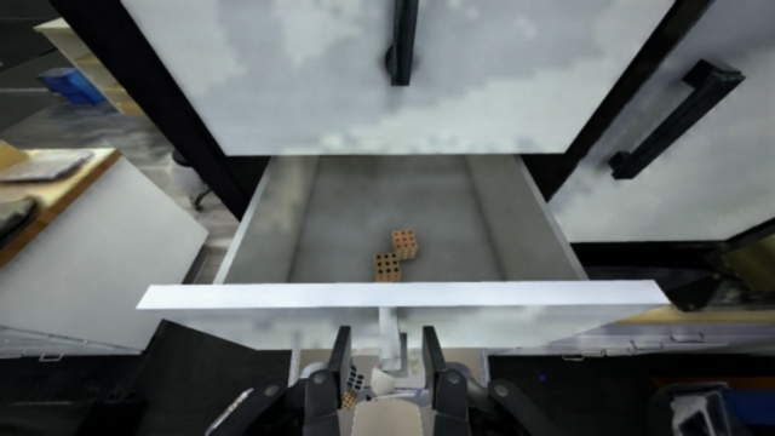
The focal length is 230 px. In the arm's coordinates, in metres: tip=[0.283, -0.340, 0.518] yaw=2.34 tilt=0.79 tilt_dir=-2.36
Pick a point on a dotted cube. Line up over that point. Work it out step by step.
Dotted cube: at (405, 244)
Spot straight below the gripper: (388, 378)
Error right in the picture ≈ 0.023 m
Error up in the picture ≈ 0.124 m
Picture right, in the arm's axes = (cos(yaw), sin(yaw)) = (cos(2.34), sin(2.34)) = (-0.696, 0.718)
Picture up, in the arm's axes = (-sin(yaw), cos(yaw)) = (-0.718, -0.696)
Move = error right × picture right + error up × picture up = 0.023 × (-0.696, 0.718) + 0.124 × (-0.718, -0.696) = (-0.105, -0.070) m
Goal = tip + move = (0.283, -0.340) + (-0.105, -0.070) = (0.178, -0.410) m
Distance to move = √((-0.105)² + (-0.070)²) = 0.126 m
Already lined up (within 0.02 m)? 0.126 ≥ 0.02, so no
